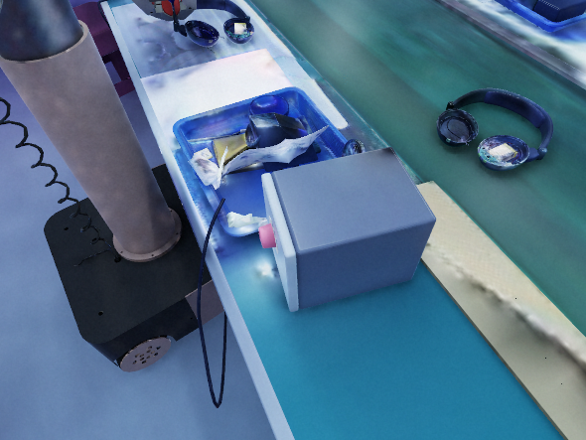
Query: Find the distance between pixel <548, 407> and the camera.
Options: 8 in | 2 in | 16 in | 4 in
Result: 16 in
Query: Calculate the distance from pixel <105, 108> to pixel <548, 386>.
Options: 10 in | 32 in | 18 in | 6 in
Result: 32 in
Query: What's the straight distance from pixel <291, 310> over to the dark blue headphones at <240, 24>?
Options: 127 in | 12 in | 26 in | 58 in
Result: 26 in
Query: Estimate the camera's range to pixel <500, 252>.
Options: 40 in | 20 in
Result: 20 in
Query: which is deeper pixel <176, 306> or the dark blue headphones at <240, 24>
Options: pixel <176, 306> | the dark blue headphones at <240, 24>
Result: pixel <176, 306>
Query: Who is nearer to the camera, pixel <291, 310> or pixel <521, 45>?
Options: pixel <291, 310> | pixel <521, 45>
Result: pixel <291, 310>
Query: So how far away from us is pixel <548, 386> in this picture?
Options: 10 in | 16 in | 6 in
Result: 16 in
Query: what is distance of pixel <105, 108> to the camera
Options: 111 in | 46 in | 71 in | 30 in
Result: 30 in
